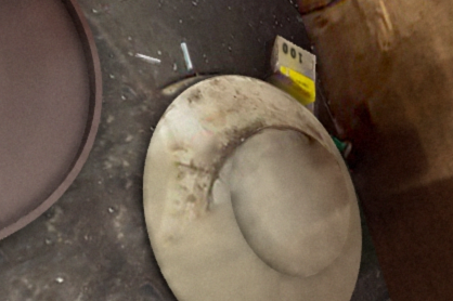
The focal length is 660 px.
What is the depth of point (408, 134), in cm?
52.9
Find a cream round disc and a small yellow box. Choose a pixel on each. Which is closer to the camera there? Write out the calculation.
Cream round disc: at (264, 209), depth ≈ 42.1 cm
Small yellow box: at (295, 74), depth ≈ 53.1 cm
Compare the depths: 42.1 < 53.1
Answer: cream round disc
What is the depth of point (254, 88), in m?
0.499
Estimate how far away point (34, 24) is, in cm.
38.0
